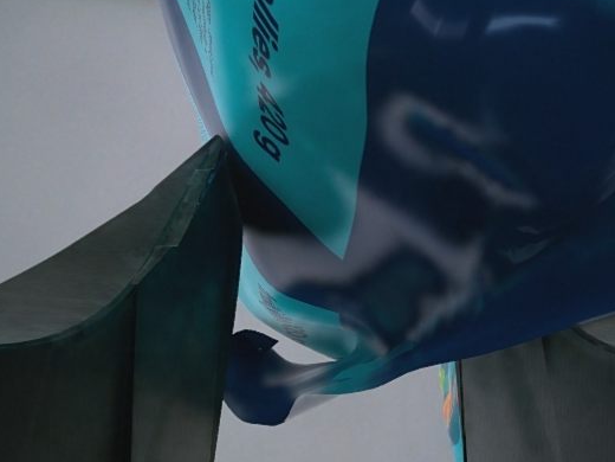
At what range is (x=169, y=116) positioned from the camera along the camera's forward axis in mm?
781

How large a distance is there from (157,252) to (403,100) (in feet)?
0.13

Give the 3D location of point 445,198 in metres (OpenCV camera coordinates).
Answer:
(0.014, -0.003, 0.089)

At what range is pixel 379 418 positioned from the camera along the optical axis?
0.70 m

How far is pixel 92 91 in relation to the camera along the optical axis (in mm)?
791

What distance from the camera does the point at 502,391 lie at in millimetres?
103

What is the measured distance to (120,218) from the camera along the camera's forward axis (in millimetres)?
108

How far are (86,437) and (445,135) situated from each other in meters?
0.04

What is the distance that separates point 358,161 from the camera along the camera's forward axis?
96mm

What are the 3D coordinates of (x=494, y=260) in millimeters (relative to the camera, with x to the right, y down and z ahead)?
(17, 3, 80)

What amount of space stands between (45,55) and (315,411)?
41.1 cm

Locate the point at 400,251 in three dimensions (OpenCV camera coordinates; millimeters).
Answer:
(12, 3, 108)

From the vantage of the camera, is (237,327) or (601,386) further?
(237,327)

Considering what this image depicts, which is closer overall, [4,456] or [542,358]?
[4,456]

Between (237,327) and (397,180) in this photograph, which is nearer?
(397,180)

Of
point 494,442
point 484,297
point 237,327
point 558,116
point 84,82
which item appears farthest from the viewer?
point 84,82

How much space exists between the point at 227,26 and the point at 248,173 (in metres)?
0.03

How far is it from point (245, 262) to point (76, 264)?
7.9 centimetres

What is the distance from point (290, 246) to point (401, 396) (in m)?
0.59

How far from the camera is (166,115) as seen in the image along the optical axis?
0.78m

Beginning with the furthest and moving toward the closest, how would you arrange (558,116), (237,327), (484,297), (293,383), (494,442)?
(237,327), (293,383), (494,442), (484,297), (558,116)

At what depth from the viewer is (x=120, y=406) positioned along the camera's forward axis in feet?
0.29

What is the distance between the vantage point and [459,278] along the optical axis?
95 mm
